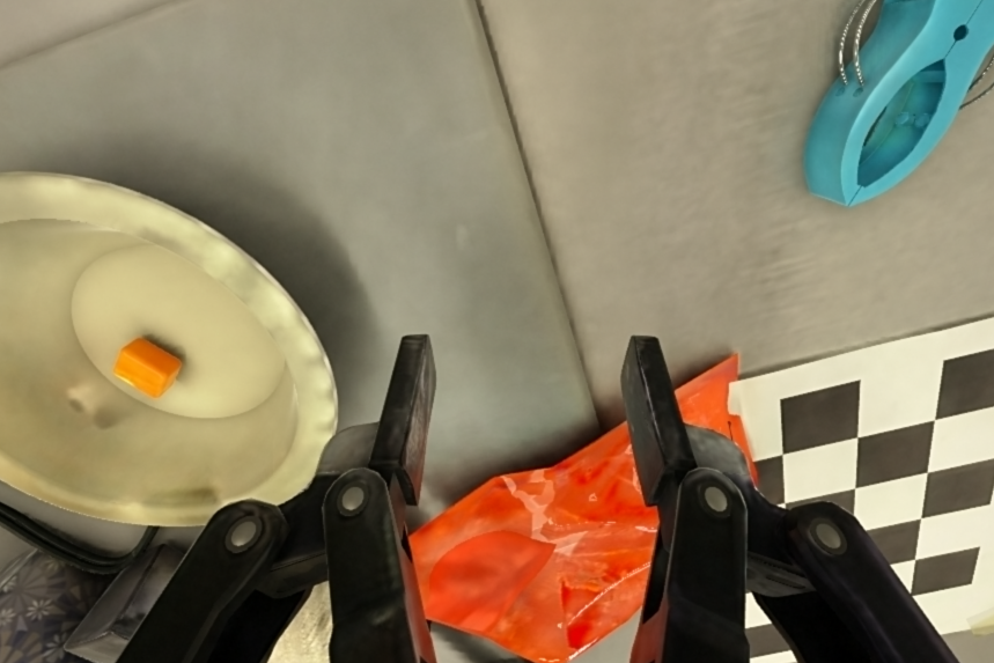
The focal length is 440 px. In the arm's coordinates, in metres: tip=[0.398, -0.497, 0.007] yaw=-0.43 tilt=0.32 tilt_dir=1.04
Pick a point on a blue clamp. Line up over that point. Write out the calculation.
Blue clamp: at (918, 39)
Going straight down, the gripper lands at: (518, 261)
Offset right in the image ≈ 0.129 m
Offset up in the image ≈ 0.081 m
Image right, in the arm's axes = (cos(yaw), sin(yaw)) = (cos(-0.43), sin(-0.43)) = (0.909, -0.417)
Image up, in the arm's axes = (-sin(yaw), cos(yaw)) = (0.417, 0.909)
Move = offset right × image right + offset up × image up = 0.129 × (0.909, -0.417) + 0.081 × (0.417, 0.909) = (0.151, 0.020) m
New position = tip + move = (0.398, -0.497) + (0.151, 0.020) = (0.549, -0.477) m
Length of the move = √(0.151² + 0.020²) = 0.152 m
Lined up before moving (within 0.02 m)? 0.152 ≥ 0.02, so no
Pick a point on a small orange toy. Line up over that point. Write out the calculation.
Small orange toy: at (151, 370)
Going straight down, the gripper lands at: (518, 261)
Offset right in the image ≈ -0.157 m
Offset up in the image ≈ -0.041 m
Image right, in the arm's axes = (cos(yaw), sin(yaw)) = (cos(-0.43), sin(-0.43)) = (0.909, -0.417)
Image up, in the arm's axes = (-sin(yaw), cos(yaw)) = (0.417, 0.909)
Move = offset right × image right + offset up × image up = -0.157 × (0.909, -0.417) + (-0.041) × (0.417, 0.909) = (-0.160, 0.028) m
New position = tip + move = (0.398, -0.497) + (-0.160, 0.028) = (0.238, -0.469) m
Length of the move = √((-0.160)² + 0.028²) = 0.162 m
Lined up before moving (within 0.02 m)? 0.162 ≥ 0.02, so no
